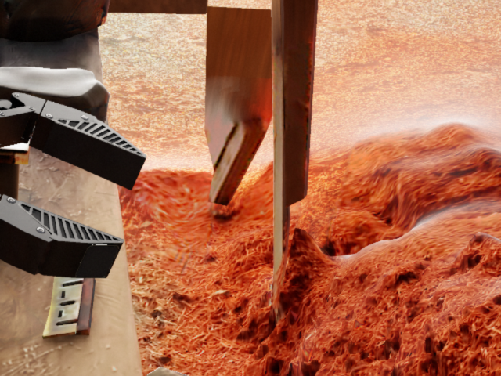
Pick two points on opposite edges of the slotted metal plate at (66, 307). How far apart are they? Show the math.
Actual size: about 3.4 cm
Opposite edges: (50, 306), (92, 311)
Apparent size = sqrt((92 - 50)^2 + (311 - 306)^2) = 42 px
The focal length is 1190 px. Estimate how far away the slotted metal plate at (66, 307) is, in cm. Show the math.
Depth = focal length * actual size / apparent size = 1190 * 3.4 / 42 = 96.3 cm
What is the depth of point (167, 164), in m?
2.567
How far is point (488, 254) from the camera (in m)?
1.590
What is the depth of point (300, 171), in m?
1.931
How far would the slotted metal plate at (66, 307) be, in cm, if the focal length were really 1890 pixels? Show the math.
Depth = focal length * actual size / apparent size = 1890 * 3.4 / 42 = 153.0 cm
